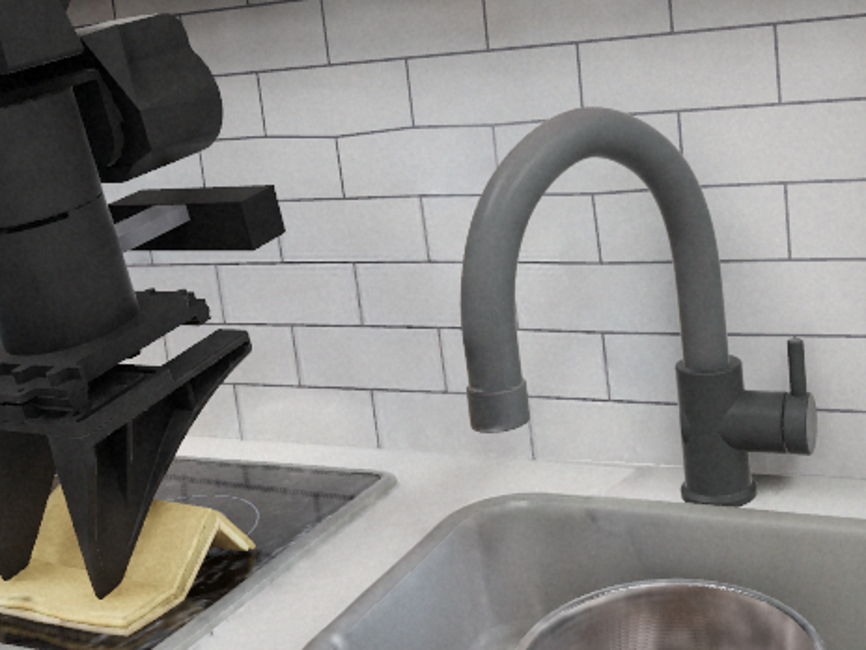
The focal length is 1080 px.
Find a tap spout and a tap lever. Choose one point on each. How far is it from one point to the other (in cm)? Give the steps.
Tap spout: at (687, 232), depth: about 49.4 cm
Tap lever: at (794, 432), depth: about 48.9 cm
Difference in the image plane: about 10.2 cm
Depth difference = 49.4 - 48.9 = 0.5 cm
Straight-line distance = sqrt(difference in the image plane^2 + depth difference^2) = sqrt(10.2^2 + 0.5^2) = 10.2 cm
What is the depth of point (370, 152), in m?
0.60
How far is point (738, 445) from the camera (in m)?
0.50
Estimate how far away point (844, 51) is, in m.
0.49
